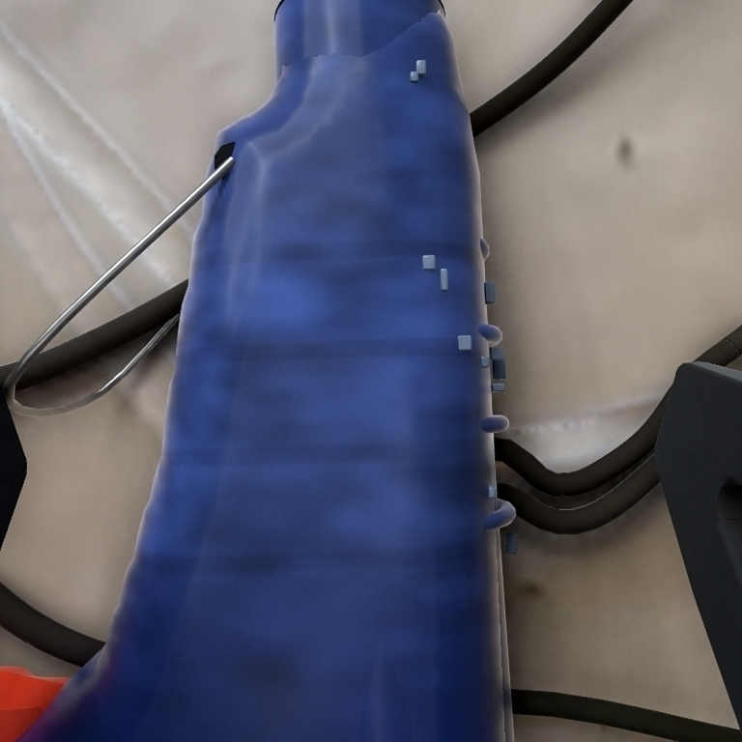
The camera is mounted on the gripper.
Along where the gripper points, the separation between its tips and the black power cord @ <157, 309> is 3.0 cm.
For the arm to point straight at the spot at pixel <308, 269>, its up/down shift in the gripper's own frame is 1.7 cm up.
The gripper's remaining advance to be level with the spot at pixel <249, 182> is 1.5 cm.
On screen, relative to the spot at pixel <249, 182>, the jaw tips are lower.
